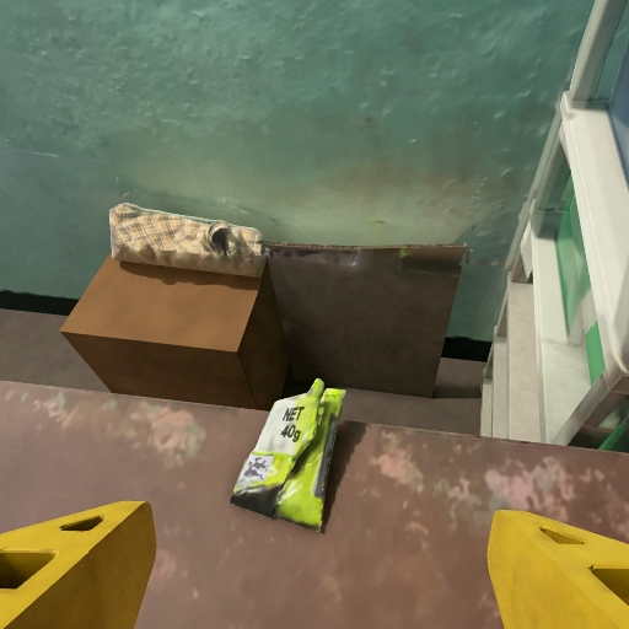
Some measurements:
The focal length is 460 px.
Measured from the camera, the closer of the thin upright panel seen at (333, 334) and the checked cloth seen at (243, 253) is the checked cloth.
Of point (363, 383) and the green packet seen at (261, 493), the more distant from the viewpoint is point (363, 383).
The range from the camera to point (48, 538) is 7.3 cm.
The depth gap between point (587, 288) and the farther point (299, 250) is 27.2 cm.
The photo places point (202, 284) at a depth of 88.6 cm.
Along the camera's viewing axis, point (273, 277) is 85.5 cm out.
